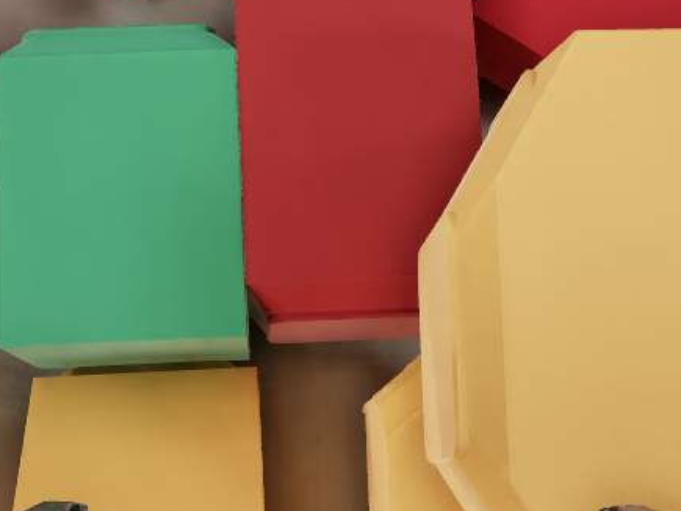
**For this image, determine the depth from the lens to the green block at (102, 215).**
163 millimetres

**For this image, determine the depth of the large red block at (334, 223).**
165 millimetres

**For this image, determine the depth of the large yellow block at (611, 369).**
131 millimetres

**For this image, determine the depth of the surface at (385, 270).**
164 millimetres

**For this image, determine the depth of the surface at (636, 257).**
134 millimetres

